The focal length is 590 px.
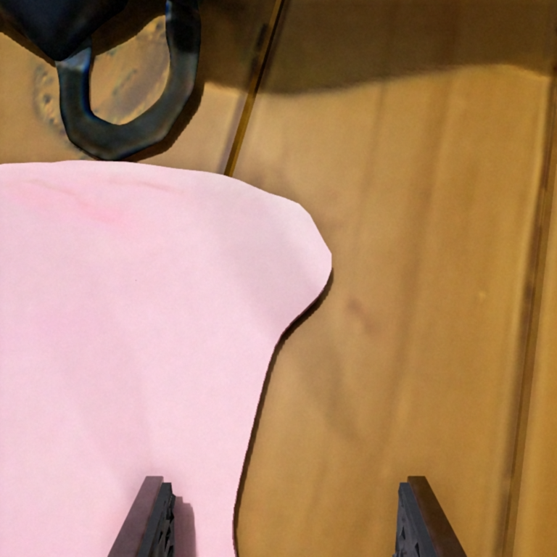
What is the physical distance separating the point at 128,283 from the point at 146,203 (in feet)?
0.077

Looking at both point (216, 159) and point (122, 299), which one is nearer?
point (122, 299)

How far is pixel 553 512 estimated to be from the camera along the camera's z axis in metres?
0.156

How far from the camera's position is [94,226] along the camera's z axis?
0.543 ft

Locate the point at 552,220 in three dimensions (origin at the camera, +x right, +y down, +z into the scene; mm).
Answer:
(83, -18, 180)

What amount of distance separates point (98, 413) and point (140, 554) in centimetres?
5.0

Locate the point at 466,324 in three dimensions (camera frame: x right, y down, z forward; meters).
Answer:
(0.054, 0.013, 0.170)

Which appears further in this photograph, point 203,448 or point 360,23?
point 360,23

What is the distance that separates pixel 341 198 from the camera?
7.14 inches

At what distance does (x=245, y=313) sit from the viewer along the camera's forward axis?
0.534 ft

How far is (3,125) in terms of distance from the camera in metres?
0.188

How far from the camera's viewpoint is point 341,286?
0.173 meters

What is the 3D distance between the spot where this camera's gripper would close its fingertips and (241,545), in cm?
2.4

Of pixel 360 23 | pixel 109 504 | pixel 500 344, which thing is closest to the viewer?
pixel 109 504

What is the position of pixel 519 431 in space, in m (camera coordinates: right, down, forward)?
(0.067, 0.042, 0.163)

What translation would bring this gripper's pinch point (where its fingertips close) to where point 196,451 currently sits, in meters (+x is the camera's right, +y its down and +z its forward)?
(-0.023, -0.012, 0.015)

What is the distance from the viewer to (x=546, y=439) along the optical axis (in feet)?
0.529

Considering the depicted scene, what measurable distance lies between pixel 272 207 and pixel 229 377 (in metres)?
0.050

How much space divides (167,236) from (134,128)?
1.62 inches

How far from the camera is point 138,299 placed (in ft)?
0.528

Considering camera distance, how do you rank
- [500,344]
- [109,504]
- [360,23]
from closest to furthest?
[109,504] → [500,344] → [360,23]

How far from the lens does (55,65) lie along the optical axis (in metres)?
0.194

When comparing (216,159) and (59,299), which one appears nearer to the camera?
(59,299)

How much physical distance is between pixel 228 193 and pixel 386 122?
2.30 inches

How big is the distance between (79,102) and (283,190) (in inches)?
2.80

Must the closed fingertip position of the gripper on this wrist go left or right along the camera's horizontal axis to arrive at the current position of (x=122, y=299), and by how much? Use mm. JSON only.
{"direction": "left", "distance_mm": 44}
